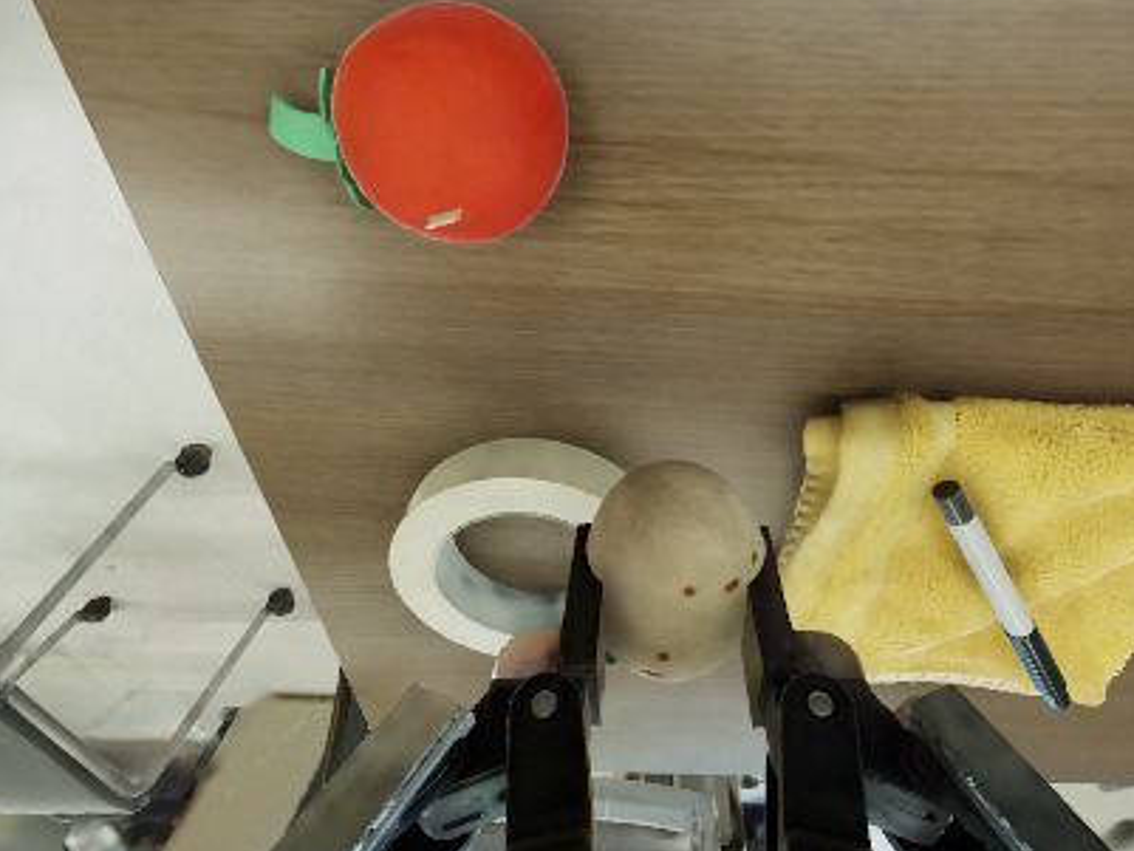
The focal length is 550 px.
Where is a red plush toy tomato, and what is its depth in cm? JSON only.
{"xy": [453, 128], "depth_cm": 11.3}
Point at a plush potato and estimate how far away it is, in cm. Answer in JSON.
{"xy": [682, 532], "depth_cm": 10.6}
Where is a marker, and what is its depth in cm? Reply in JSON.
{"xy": [982, 552], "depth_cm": 20.4}
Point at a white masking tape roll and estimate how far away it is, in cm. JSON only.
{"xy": [572, 487], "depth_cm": 20.2}
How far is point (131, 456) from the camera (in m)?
1.16
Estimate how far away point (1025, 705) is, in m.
0.32
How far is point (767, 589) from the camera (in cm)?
11.3
